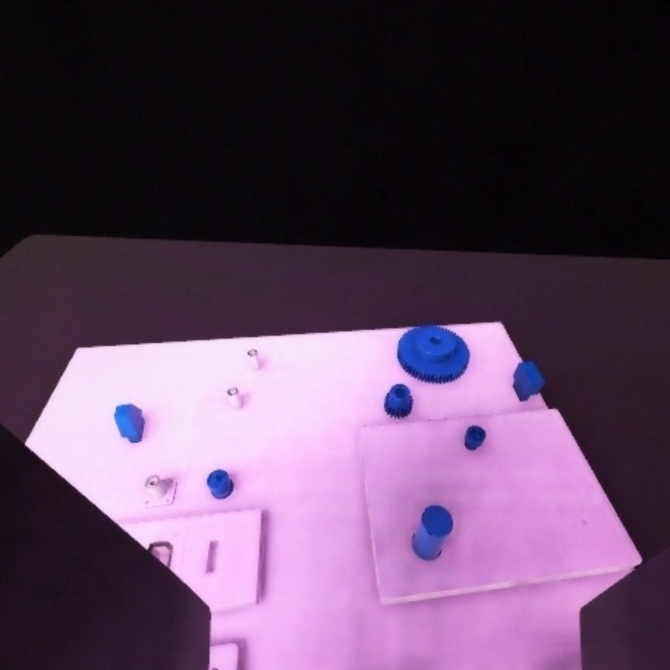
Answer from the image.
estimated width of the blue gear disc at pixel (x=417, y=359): 6.2 cm
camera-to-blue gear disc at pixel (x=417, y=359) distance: 32.1 cm
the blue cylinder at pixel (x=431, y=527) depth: 18.9 cm
